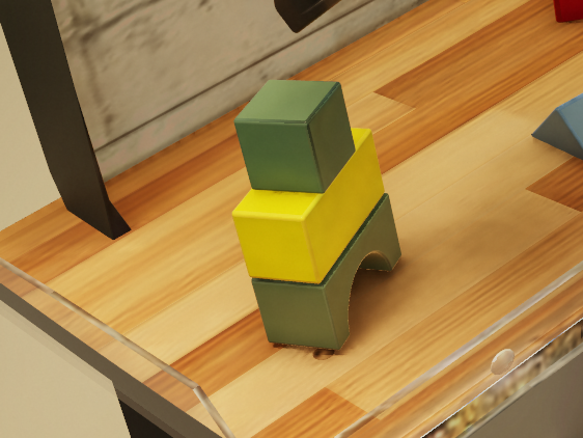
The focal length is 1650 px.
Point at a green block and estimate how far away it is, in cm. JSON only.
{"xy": [278, 118], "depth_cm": 55.8}
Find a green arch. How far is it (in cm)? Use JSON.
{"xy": [294, 315], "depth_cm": 58.8}
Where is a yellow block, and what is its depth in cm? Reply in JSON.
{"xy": [278, 241], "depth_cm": 56.9}
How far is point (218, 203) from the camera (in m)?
0.697
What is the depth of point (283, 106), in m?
0.565
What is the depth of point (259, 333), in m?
0.612
